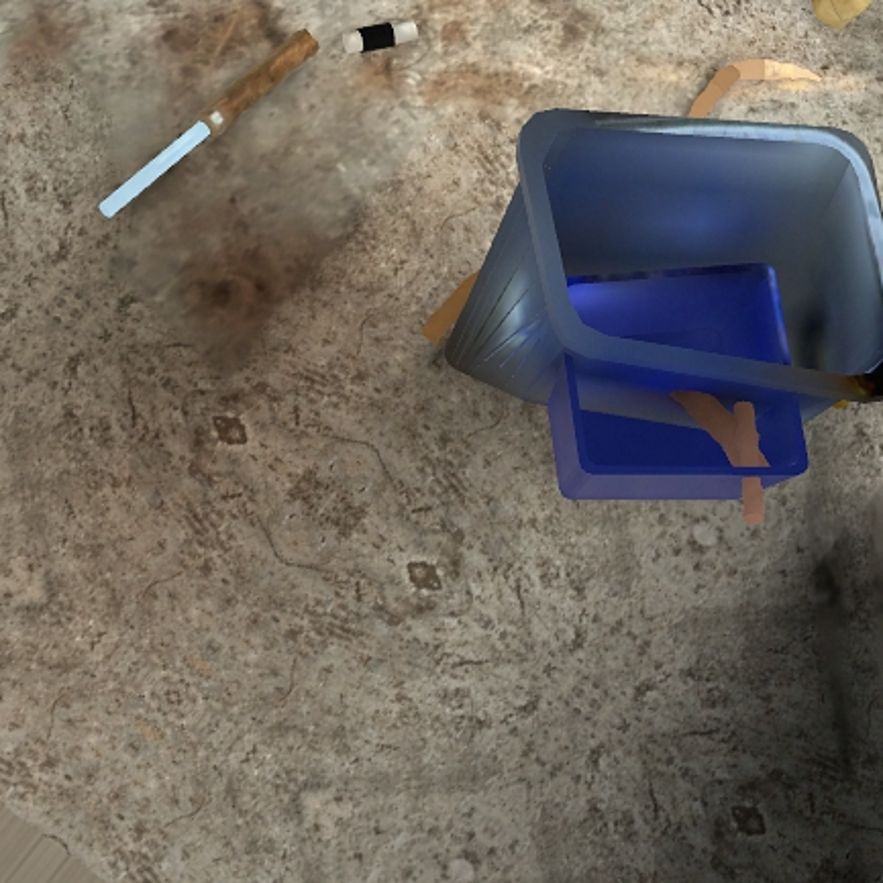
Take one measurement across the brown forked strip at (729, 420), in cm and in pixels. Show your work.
Real size ≈ 5.9 cm
Opposite edges: (712, 437), (750, 402)
Size in pixels = √((750 − 712)² + (437 − 402)²) = 52 px
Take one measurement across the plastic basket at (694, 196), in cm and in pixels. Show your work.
Real size ≈ 36.5 cm
Opposite edges: (672, 424), (693, 118)
Size in pixels = √((693 − 672)² + (424 − 118)²) = 307 px
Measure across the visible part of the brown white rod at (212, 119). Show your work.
Real size ≈ 33.7 cm
Opposite edges: (102, 213), (311, 36)
Size in pixels = √((311 − 102)² + (213 − 36)²) = 274 px
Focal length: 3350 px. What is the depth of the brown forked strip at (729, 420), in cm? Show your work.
Distance = focal length × real size / size in pixels = 3350 × 5.9 / 52 = 380.1 cm
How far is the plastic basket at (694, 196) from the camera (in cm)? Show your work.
Distance = focal length × real size / size in pixels = 3350 × 36.5 / 307 = 398.3 cm
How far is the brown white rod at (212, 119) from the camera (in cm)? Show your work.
Distance = focal length × real size / size in pixels = 3350 × 33.7 / 274 = 412.0 cm
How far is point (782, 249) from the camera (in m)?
3.945
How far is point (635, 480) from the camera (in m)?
3.780
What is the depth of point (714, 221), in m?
3.897
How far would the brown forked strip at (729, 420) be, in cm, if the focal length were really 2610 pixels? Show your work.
Distance = focal length × real size / size in pixels = 2610 × 5.9 / 52 = 296.1 cm
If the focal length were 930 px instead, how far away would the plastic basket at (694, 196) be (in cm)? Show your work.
Distance = focal length × real size / size in pixels = 930 × 36.5 / 307 = 110.6 cm
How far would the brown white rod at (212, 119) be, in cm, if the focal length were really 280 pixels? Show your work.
Distance = focal length × real size / size in pixels = 280 × 33.7 / 274 = 34.4 cm
